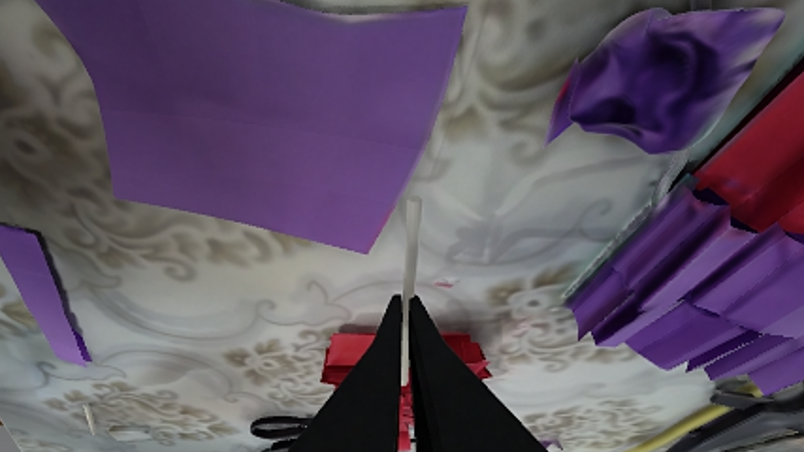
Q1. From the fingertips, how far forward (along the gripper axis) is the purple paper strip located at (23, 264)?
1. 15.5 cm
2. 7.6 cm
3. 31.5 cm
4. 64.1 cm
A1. 2

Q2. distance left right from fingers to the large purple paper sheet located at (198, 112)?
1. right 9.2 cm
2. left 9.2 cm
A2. 2

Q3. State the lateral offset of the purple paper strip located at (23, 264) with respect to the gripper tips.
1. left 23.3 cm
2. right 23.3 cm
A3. 1

